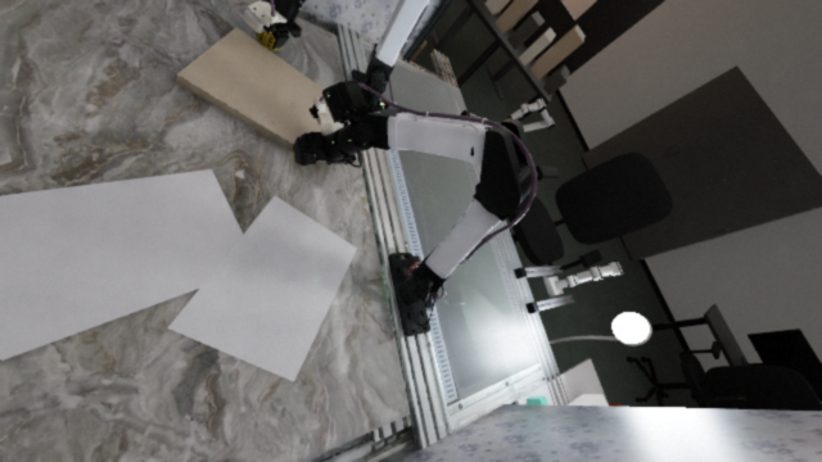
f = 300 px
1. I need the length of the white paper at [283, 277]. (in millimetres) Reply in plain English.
At full length, the white paper at [283, 277] measures close to 295 millimetres.
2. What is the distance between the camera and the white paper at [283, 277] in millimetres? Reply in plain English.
The white paper at [283, 277] has a depth from the camera of 577 millimetres.
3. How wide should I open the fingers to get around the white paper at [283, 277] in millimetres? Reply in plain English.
The width of the white paper at [283, 277] is about 209 millimetres.
